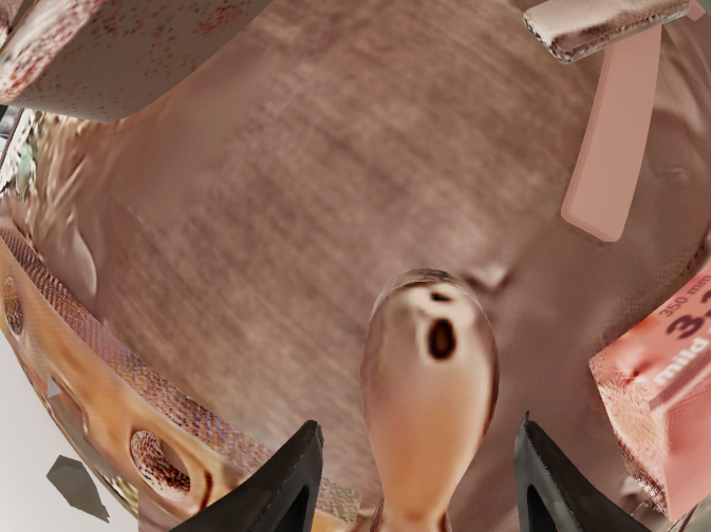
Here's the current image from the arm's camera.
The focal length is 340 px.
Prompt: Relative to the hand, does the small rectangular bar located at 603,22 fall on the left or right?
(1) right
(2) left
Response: (1) right

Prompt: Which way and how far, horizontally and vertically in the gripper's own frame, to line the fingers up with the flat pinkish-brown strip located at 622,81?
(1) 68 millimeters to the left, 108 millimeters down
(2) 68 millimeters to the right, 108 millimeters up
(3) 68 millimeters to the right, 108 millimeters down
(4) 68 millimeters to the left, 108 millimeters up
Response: (2) 68 millimeters to the right, 108 millimeters up

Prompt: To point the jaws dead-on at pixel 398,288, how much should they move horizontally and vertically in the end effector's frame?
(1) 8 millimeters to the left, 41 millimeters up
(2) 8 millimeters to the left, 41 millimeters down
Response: (1) 8 millimeters to the left, 41 millimeters up

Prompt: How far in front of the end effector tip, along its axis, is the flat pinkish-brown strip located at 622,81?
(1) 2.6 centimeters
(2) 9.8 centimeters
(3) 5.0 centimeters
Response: (3) 5.0 centimeters

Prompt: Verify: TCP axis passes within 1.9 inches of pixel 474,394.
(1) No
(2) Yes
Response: (2) Yes

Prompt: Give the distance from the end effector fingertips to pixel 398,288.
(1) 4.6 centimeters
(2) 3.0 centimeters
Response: (1) 4.6 centimeters

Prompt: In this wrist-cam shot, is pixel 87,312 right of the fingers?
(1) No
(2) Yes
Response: (1) No

